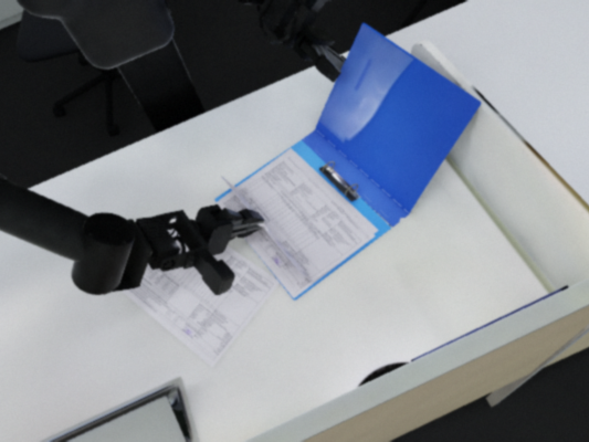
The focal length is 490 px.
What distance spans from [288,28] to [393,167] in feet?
5.592

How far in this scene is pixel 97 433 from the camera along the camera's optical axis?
2.790 feet

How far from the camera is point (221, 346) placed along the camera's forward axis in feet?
3.078

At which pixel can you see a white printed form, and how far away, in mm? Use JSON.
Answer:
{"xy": [307, 232], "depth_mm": 1026}

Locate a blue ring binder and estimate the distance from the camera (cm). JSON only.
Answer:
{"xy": [364, 133], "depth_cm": 105.9}

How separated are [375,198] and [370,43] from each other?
31.9 centimetres

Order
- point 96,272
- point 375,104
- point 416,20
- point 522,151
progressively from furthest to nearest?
point 416,20 > point 375,104 > point 522,151 > point 96,272

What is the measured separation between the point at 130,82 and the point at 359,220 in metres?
0.661

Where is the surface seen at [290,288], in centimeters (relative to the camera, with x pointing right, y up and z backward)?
(-0.9, -13.5, -97.3)

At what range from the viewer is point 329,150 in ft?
3.704

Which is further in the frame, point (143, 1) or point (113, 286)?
point (143, 1)

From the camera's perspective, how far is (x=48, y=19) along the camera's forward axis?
202.2cm

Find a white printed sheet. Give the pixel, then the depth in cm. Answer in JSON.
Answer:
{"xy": [340, 198], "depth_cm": 106.0}

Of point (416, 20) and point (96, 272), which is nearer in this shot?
point (96, 272)

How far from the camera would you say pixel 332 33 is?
2404mm

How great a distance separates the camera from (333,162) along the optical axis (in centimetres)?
111.1

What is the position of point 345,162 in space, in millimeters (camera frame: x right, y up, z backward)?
(114, 131, -1106)

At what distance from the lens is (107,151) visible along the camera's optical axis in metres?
2.242

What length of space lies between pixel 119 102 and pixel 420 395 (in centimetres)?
216.0

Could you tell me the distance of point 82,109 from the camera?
7.897 ft
